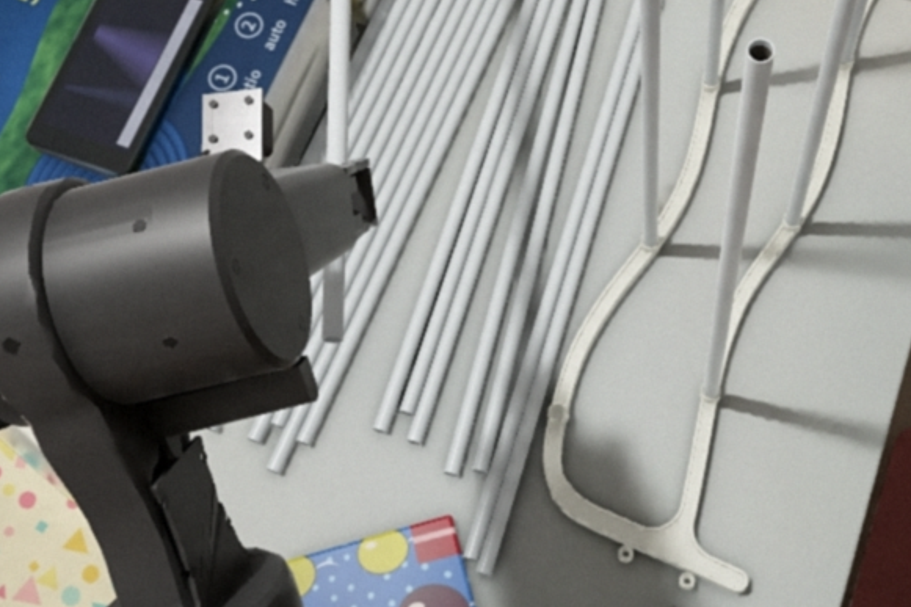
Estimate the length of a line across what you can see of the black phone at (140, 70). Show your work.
Physical size ≈ 8.9 cm
Opposite edges: (73, 36), (180, 90)
Size in the image = √((180 − 73)² + (90 − 36)²) = 120 px
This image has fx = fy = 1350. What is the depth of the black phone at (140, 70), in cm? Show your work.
Distance from the camera = focal length × physical size ÷ size in the image = 1350 × 8.9 ÷ 120 = 100.1 cm
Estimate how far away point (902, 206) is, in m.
1.044
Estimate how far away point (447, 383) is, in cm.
100.3
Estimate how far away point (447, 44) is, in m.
1.099
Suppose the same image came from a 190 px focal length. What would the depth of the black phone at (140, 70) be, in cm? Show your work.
Distance from the camera = focal length × physical size ÷ size in the image = 190 × 8.9 ÷ 120 = 14.1 cm
